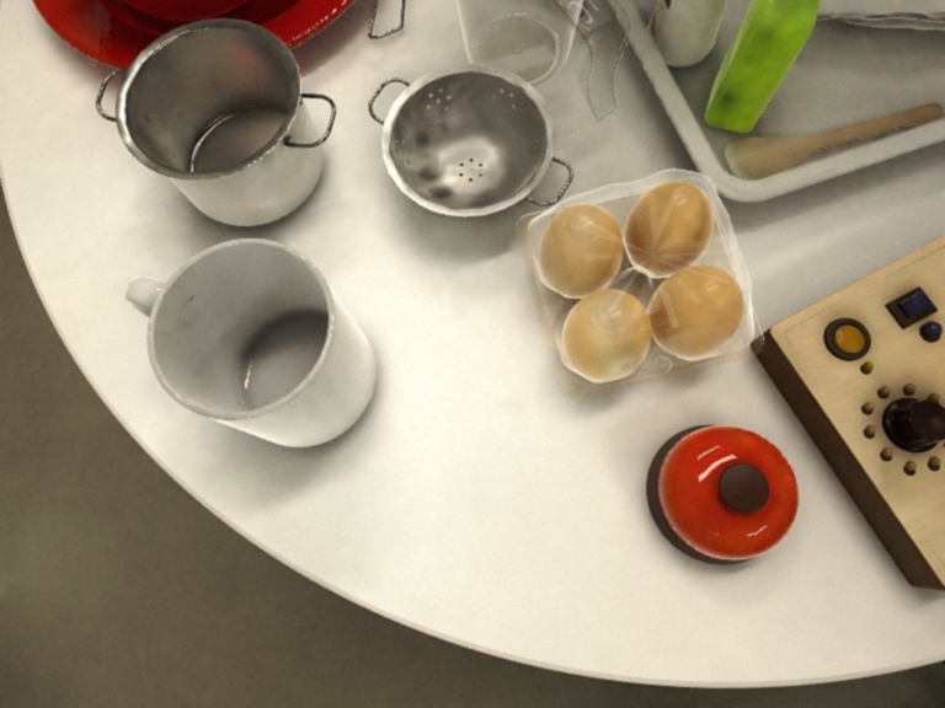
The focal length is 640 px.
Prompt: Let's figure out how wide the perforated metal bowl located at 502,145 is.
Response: 98 millimeters

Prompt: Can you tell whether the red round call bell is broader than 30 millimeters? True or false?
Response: true

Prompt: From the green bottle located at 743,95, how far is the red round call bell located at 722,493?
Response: 221 millimeters

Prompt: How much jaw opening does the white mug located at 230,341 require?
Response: 83 millimeters

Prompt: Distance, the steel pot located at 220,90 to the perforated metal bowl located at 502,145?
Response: 178 millimeters

